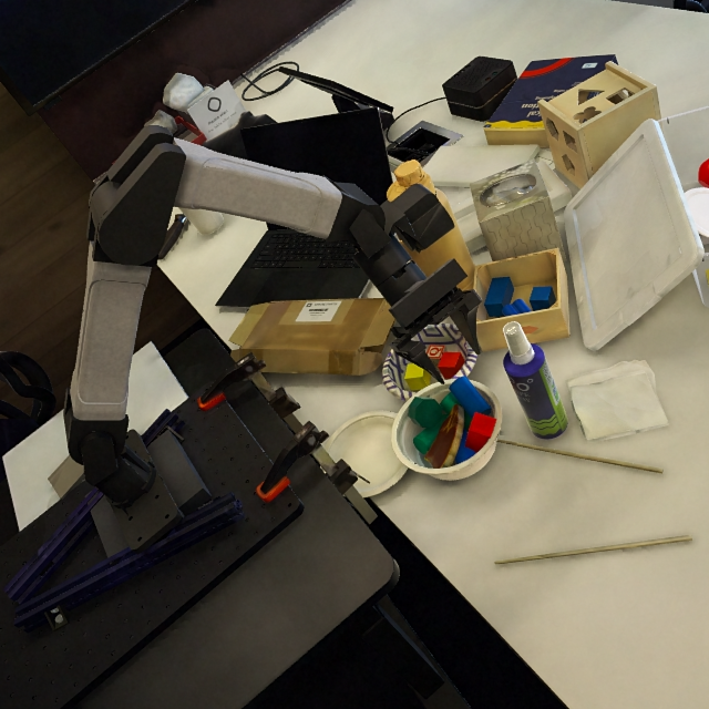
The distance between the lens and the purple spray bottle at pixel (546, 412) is 90.1 cm.
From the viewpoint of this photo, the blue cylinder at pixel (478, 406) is 94.3 cm away.
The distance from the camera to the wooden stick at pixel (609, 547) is 80.9 cm.
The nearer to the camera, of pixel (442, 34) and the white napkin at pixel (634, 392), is the white napkin at pixel (634, 392).
